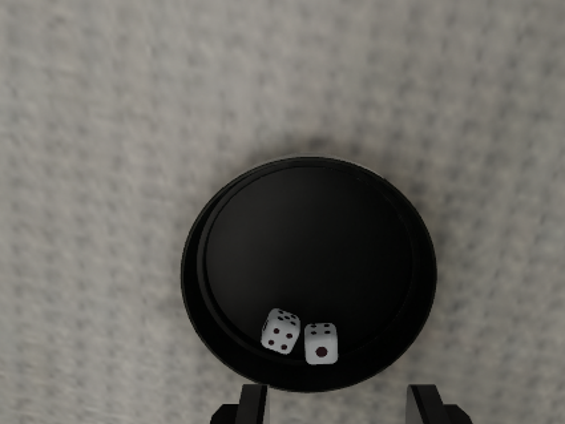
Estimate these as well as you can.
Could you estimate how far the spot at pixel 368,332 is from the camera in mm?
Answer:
209
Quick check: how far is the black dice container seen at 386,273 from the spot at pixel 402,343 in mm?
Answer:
24
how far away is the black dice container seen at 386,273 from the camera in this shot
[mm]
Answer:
202
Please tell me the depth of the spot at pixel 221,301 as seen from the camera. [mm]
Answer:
207
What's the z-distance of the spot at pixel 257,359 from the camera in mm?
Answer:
207
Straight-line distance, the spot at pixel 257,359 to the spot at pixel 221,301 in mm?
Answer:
24
